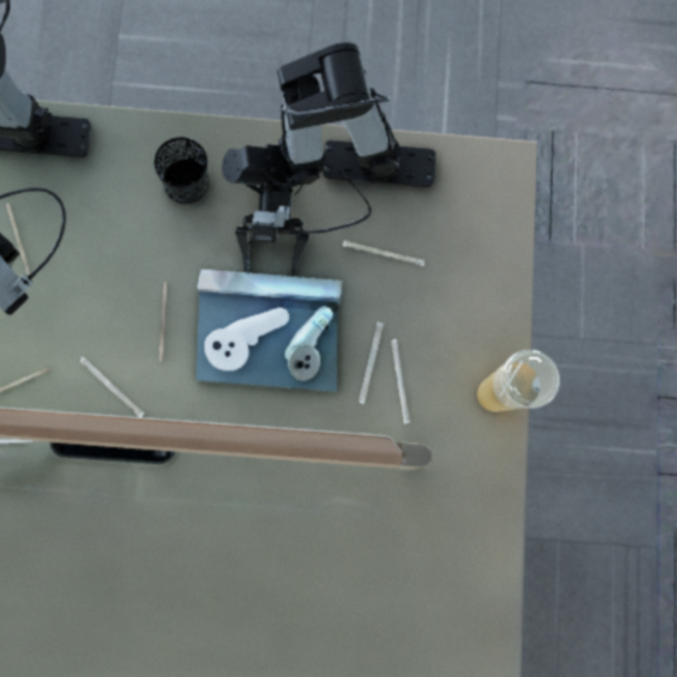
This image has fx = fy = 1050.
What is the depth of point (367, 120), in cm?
161.8
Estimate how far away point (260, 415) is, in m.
1.792
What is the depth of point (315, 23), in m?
2.774
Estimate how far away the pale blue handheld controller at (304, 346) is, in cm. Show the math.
True size ≈ 11.7 cm
Edge pixels: (297, 379), (313, 314)
Size in the image = √((313 − 297)² + (379 − 314)²) = 67 px
Distance from the camera = focal length × true size ÷ size in the image = 1050 × 11.7 ÷ 67 = 183.4 cm
